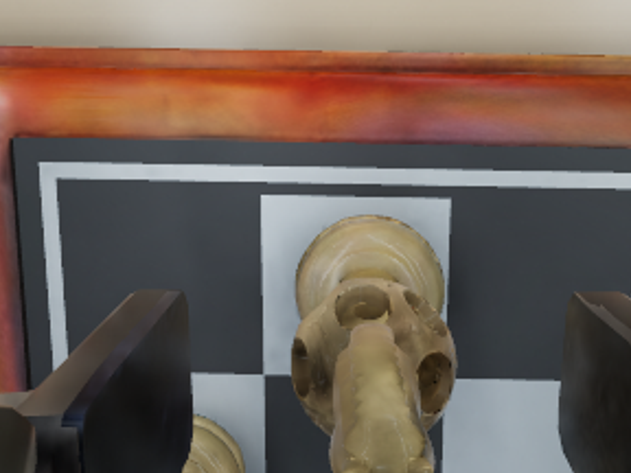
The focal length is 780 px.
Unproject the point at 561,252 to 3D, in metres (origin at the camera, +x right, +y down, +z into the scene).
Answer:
(0.052, 0.003, 0.162)

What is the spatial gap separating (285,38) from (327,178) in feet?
0.121

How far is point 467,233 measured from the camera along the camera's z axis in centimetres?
16.2

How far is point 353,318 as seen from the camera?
115 mm

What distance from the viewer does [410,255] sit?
152mm

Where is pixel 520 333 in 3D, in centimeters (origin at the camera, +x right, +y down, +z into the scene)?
(4.4, 2.1, 16.6)

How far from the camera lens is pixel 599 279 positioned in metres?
0.163

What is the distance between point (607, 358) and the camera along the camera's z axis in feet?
0.269

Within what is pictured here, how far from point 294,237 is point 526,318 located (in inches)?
2.08

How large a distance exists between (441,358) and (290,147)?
63 millimetres

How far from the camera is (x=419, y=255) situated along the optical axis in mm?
153

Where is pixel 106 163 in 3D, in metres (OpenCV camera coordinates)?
(-0.043, -0.015, 0.163)

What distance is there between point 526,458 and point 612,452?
3.88 inches

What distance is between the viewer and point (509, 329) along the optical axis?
0.544ft

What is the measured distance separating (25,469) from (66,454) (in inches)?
0.45

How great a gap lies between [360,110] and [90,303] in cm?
7.1

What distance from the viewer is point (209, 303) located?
0.551ft

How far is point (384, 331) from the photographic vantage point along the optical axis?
9.2 centimetres
